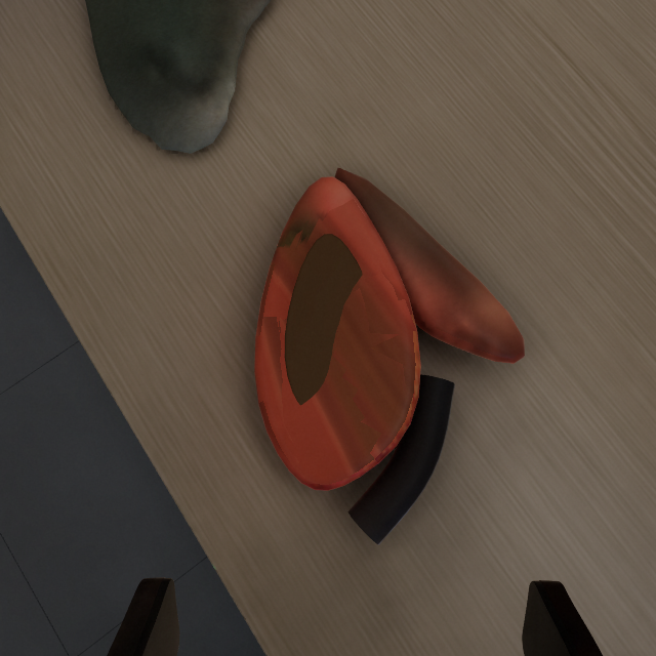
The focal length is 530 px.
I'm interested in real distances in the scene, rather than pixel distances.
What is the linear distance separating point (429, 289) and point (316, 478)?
0.089 meters

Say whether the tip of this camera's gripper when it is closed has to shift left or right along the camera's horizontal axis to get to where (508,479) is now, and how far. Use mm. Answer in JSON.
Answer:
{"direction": "right", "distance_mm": 76}

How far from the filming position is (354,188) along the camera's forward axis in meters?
0.240

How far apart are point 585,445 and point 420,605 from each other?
10.3 cm

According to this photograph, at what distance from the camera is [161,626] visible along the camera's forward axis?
11.6 cm

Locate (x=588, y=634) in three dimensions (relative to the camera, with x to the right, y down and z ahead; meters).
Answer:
(0.054, 0.063, 0.109)

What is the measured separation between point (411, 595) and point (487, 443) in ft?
0.242

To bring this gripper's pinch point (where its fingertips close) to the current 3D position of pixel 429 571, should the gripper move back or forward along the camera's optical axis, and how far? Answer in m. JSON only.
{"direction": "forward", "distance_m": 0.090}

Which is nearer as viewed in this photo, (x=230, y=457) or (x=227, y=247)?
(x=230, y=457)

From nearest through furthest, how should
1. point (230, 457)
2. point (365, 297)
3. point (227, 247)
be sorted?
point (365, 297) < point (230, 457) < point (227, 247)

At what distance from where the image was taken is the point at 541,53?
293 millimetres

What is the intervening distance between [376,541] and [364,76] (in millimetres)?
236

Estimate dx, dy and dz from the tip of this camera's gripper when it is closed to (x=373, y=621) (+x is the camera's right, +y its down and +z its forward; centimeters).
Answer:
(1.4, 6.1, 8.6)

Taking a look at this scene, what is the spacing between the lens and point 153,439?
245 millimetres

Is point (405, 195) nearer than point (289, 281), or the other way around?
point (289, 281)

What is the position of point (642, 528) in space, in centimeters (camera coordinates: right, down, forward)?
(13.9, 8.9, 23.5)

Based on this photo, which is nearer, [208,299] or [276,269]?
[276,269]

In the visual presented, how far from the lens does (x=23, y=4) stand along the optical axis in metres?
0.303

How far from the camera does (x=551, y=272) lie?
26.3cm

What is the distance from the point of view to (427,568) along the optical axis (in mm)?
232

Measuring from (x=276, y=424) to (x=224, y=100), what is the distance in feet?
0.583

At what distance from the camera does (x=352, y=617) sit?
0.745ft

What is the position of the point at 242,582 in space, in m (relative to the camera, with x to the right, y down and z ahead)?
(-0.037, 0.110, 0.231)

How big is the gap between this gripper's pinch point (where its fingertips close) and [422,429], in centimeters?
7.9

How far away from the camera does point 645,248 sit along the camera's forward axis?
26.6 centimetres

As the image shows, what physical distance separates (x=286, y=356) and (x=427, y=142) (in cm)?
14.5

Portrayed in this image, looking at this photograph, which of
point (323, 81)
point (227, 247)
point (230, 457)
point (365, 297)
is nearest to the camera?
point (365, 297)
